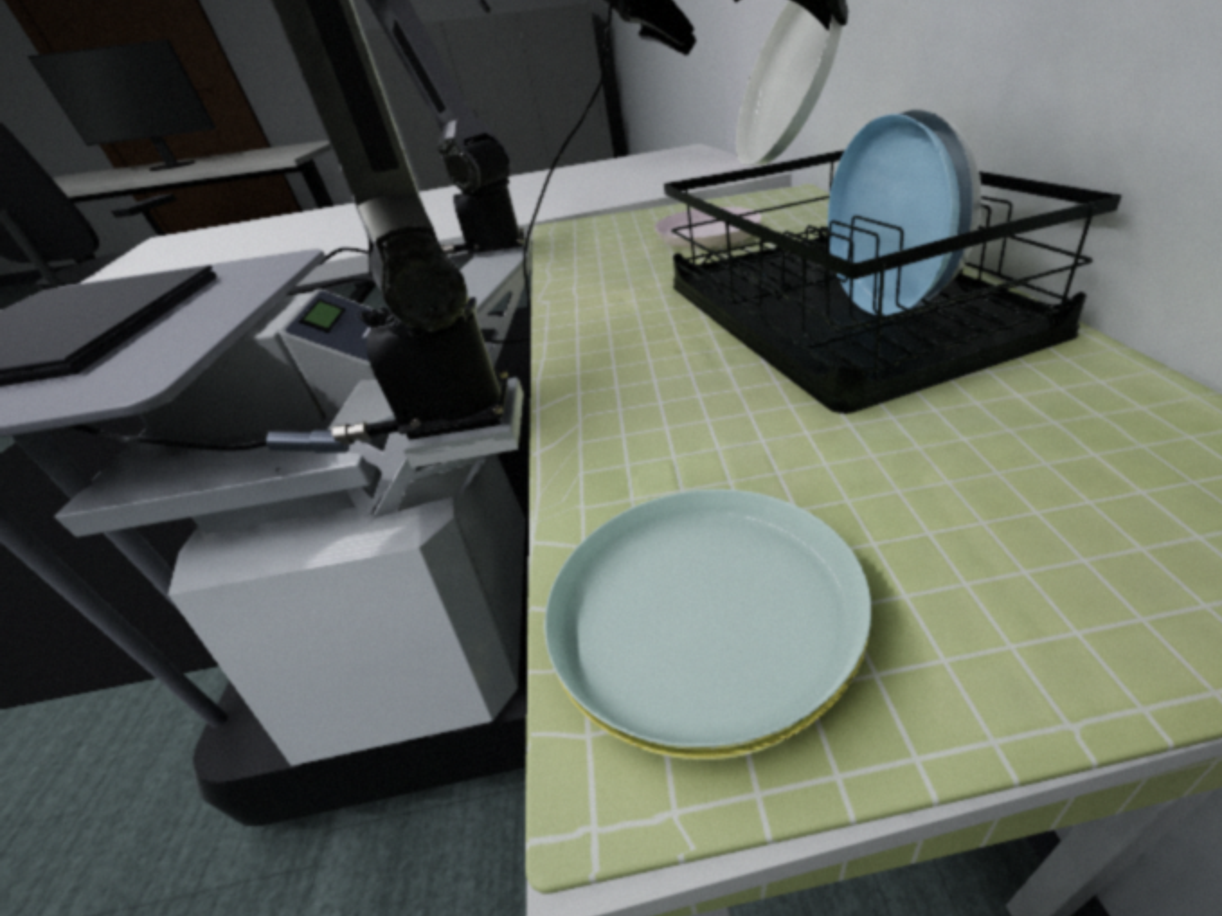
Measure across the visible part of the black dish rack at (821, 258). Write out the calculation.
Real size ≈ 47.0 cm
Edge pixels: (680, 237), (1068, 297)
Size in the image = √((1068 - 680)² + (297 - 237)²) = 393 px
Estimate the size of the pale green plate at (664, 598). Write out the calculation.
Real size ≈ 18.3 cm
Edge pixels: (545, 619), (870, 619)
Size in the image = 870 - 545 = 325 px
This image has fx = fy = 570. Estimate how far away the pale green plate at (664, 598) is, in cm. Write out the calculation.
Distance = focal length × real size / size in the image = 570 × 18.3 / 325 = 32.1 cm
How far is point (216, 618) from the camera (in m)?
0.745
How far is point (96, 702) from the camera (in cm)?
126.9
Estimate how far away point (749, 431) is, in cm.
50.3
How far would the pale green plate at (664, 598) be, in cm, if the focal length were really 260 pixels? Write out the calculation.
Distance = focal length × real size / size in the image = 260 × 18.3 / 325 = 14.6 cm
